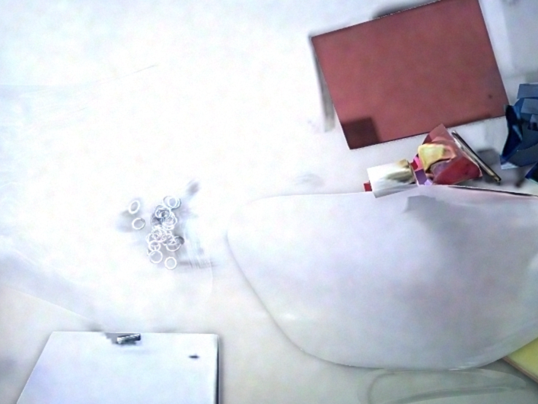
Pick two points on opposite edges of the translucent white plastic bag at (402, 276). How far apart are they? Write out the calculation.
True span ~ 20.4 cm
Edges: (402, 191), (402, 368)
Span in pixels = 368 - 191 = 177 px
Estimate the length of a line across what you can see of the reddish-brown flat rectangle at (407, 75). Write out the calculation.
True span ~ 21.0 cm
Edges: (331, 98), (493, 51)
Span in pixels = sqrt((493 - 331)**2 + (98 - 51)**2) = 169 px
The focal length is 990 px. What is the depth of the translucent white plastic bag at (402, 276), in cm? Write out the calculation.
Depth = focal length * true span / span in pixels = 990 * 20.4 / 177 = 114.1 cm
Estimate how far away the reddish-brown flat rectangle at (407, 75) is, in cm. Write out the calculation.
Depth = focal length * true span / span in pixels = 990 * 21.0 / 169 = 123.0 cm
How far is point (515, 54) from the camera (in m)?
1.242
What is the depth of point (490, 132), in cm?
121.5
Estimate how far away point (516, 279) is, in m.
1.078
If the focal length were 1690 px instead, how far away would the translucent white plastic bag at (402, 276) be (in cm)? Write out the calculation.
Depth = focal length * true span / span in pixels = 1690 * 20.4 / 177 = 194.8 cm
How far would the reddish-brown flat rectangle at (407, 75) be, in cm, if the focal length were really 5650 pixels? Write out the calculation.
Depth = focal length * true span / span in pixels = 5650 * 21.0 / 169 = 702.1 cm
